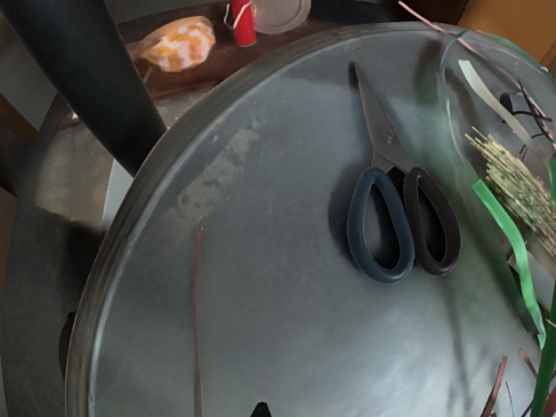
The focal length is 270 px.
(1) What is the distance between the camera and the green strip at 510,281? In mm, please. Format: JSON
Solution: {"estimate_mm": 146}
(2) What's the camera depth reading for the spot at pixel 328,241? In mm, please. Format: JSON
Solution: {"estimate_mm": 172}
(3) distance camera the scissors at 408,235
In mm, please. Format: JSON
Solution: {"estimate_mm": 158}
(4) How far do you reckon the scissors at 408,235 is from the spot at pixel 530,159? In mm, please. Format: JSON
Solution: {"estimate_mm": 215}
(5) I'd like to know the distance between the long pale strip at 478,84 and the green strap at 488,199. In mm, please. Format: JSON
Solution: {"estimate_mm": 158}
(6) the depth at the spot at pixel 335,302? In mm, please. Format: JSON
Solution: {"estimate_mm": 157}
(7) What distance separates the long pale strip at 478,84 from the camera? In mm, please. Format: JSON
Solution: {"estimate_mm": 213}
